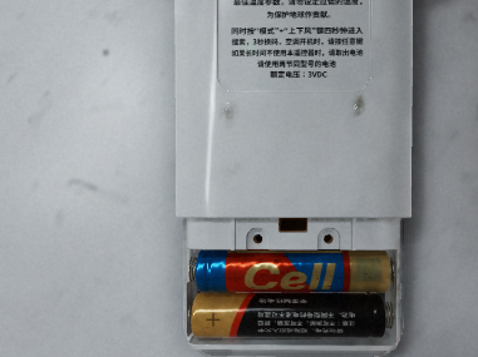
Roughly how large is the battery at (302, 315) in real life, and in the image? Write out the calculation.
True size: about 4.3 cm
Endpoints: (190, 315), (385, 315)
Size in the image = 385 - 190 = 195 px
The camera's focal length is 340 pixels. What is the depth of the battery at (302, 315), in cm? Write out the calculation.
Distance from the camera = focal length * true size / size in the image = 340 * 4.3 / 195 = 7.5 cm
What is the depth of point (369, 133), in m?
0.072
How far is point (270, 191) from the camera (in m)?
0.072
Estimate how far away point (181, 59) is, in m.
0.075
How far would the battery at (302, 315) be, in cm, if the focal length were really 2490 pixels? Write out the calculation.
Distance from the camera = focal length * true size / size in the image = 2490 * 4.3 / 195 = 54.9 cm
